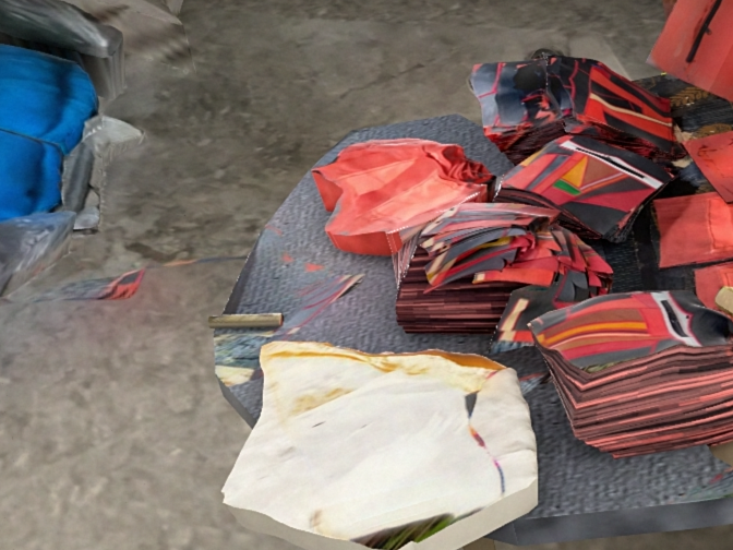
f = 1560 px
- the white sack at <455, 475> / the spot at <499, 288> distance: 45 cm
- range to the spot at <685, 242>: 268 cm
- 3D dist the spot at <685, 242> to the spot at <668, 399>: 53 cm
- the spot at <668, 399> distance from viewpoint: 221 cm
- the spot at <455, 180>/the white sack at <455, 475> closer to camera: the white sack at <455, 475>
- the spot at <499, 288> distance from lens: 257 cm
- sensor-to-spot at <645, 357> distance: 221 cm
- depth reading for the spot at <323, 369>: 251 cm
